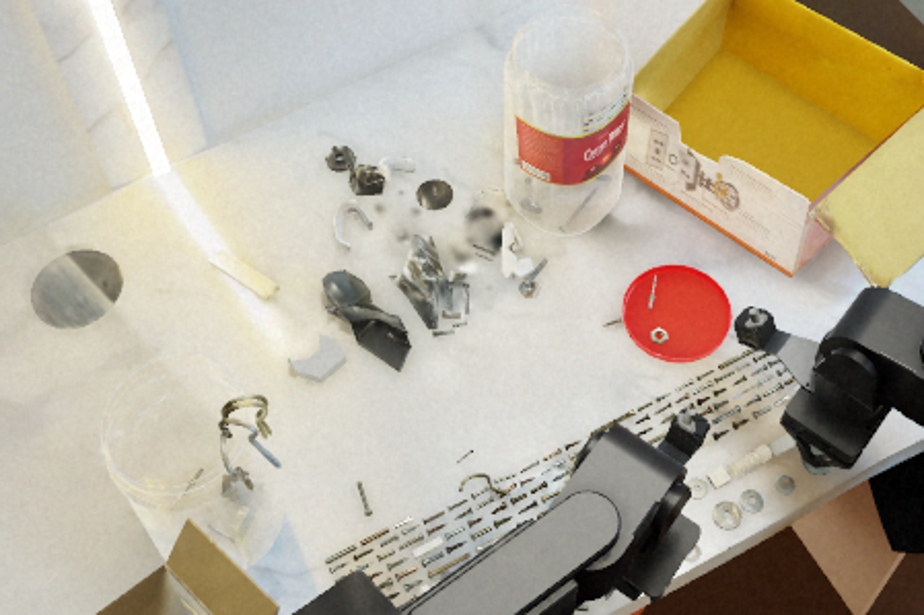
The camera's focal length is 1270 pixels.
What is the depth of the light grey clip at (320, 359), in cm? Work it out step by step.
Actual span: about 4.6 cm
Edge pixels: (298, 376), (340, 345)
Span in the image = sqrt((340 - 298)^2 + (376 - 345)^2) = 52 px
Depth = focal length * actual span / span in the image = 1270 * 4.6 / 52 = 112.3 cm
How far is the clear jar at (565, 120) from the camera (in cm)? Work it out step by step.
Actual span: about 11.7 cm
Edge pixels: (504, 120), (629, 120)
Span in the image = 629 - 504 = 125 px
Depth = focal length * actual span / span in the image = 1270 * 11.7 / 125 = 118.9 cm
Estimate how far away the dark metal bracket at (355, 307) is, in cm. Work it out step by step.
Actual span: about 11.5 cm
Edge pixels: (323, 277), (407, 357)
Span in the image = sqrt((407 - 323)^2 + (357 - 277)^2) = 116 px
Depth = focal length * actual span / span in the image = 1270 * 11.5 / 116 = 125.9 cm
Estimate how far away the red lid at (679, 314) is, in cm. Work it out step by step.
Actual span: about 10.5 cm
Edge pixels: (623, 314), (732, 314)
Span in the image = 732 - 623 = 109 px
Depth = focal length * actual span / span in the image = 1270 * 10.5 / 109 = 122.3 cm
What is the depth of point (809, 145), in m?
1.358
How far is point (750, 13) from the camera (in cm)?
137.5
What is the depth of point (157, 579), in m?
0.960
